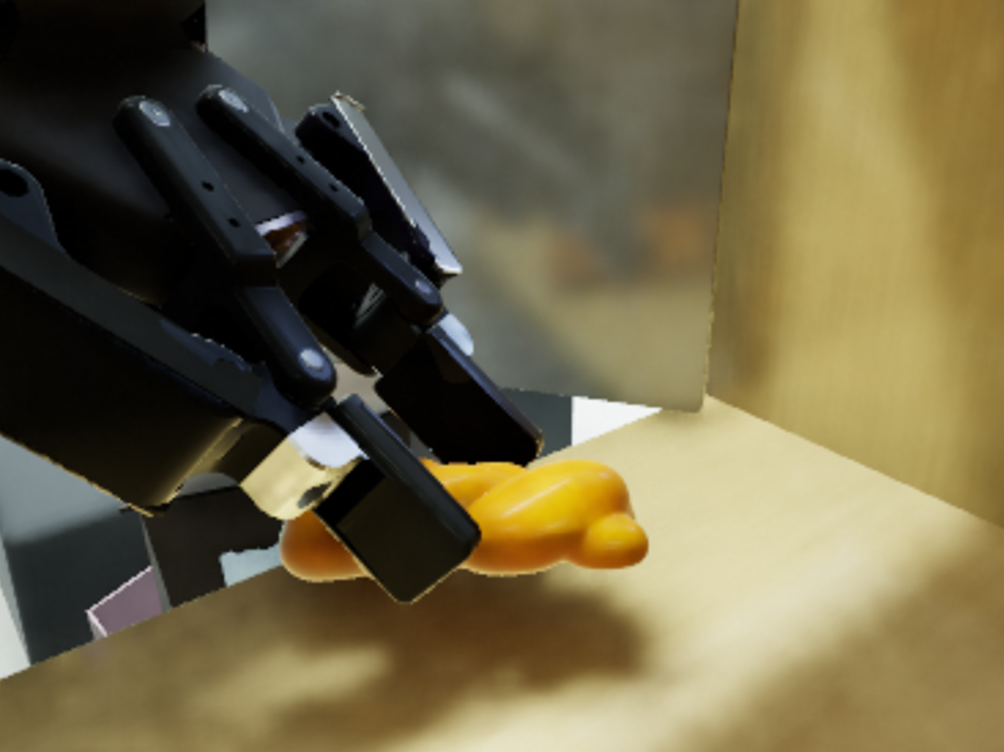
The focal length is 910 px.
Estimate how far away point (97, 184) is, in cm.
15.8
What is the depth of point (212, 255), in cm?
16.2
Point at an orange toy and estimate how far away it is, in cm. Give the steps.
Position in the image: (578, 504)
Opposite edges: (534, 468), (534, 571)
Apparent size = 571 − 468 = 103 px
Actual size ≈ 2.0 cm
Distance = focal length × actual size ÷ apparent size = 910 × 2.0 ÷ 103 = 17.7 cm
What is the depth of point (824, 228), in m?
0.253
